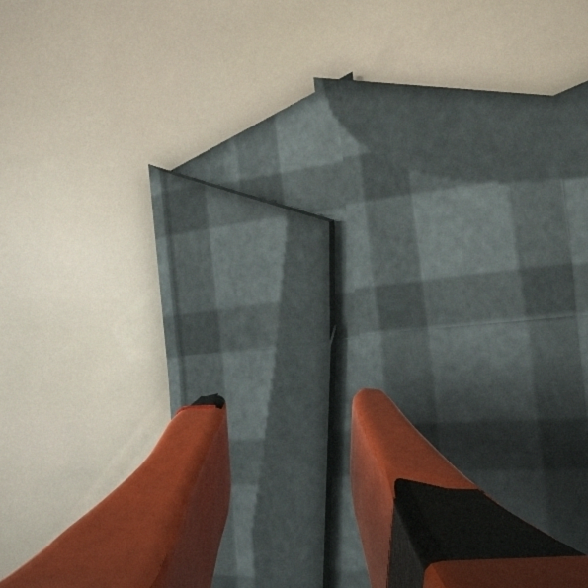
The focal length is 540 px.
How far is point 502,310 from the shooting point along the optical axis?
5.91 inches

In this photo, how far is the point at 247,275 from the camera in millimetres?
166

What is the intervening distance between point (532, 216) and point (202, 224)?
98 mm

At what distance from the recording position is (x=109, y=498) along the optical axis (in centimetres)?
8.2

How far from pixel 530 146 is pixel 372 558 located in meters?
0.115

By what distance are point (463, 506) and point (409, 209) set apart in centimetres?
9.7

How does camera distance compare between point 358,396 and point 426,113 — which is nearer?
point 358,396

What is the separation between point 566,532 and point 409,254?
0.281ft

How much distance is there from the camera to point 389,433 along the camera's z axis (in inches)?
3.94

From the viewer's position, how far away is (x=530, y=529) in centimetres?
7.3

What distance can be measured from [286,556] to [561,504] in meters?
0.078

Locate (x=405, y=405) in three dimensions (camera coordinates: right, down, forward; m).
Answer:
(0.032, 0.032, 0.156)

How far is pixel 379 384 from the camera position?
158 millimetres

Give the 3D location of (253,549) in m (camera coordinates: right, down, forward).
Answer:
(-0.012, 0.076, 0.162)

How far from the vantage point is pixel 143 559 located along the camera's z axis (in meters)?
0.067

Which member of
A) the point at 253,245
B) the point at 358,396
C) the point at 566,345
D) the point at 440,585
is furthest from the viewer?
the point at 253,245

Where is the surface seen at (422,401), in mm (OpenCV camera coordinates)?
(37, 31, 155)

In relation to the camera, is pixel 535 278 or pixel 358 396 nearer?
pixel 358 396

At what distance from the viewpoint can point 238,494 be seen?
164 millimetres

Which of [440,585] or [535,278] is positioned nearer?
[440,585]

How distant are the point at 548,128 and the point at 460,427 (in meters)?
0.087

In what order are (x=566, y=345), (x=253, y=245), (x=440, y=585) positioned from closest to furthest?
(x=440, y=585) → (x=566, y=345) → (x=253, y=245)

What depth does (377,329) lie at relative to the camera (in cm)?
15.9
